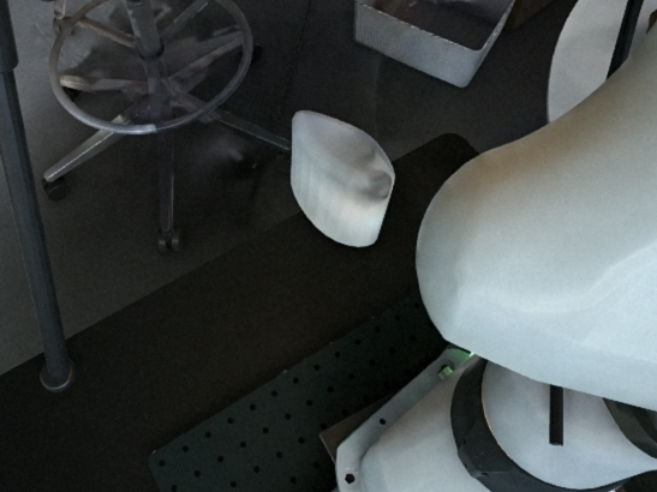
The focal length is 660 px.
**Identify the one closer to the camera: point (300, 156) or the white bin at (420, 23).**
point (300, 156)

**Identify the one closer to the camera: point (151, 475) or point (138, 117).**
point (151, 475)

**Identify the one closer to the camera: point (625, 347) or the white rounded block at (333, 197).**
point (625, 347)

